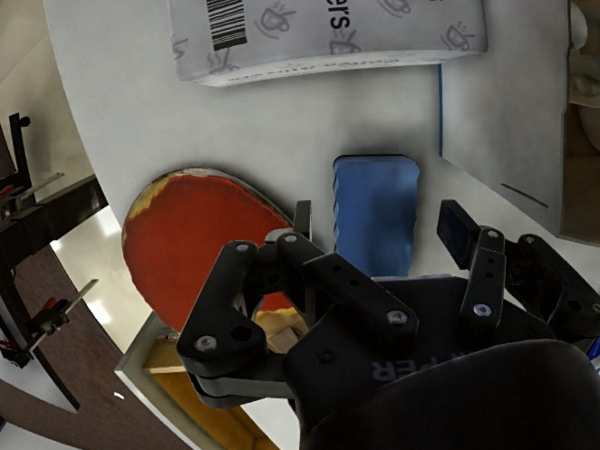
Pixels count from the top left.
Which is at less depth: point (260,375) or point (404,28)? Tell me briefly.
I'd say point (260,375).
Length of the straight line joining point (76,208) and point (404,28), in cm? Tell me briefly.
roughly 69.2 centimetres
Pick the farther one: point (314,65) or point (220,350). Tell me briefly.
That would be point (314,65).
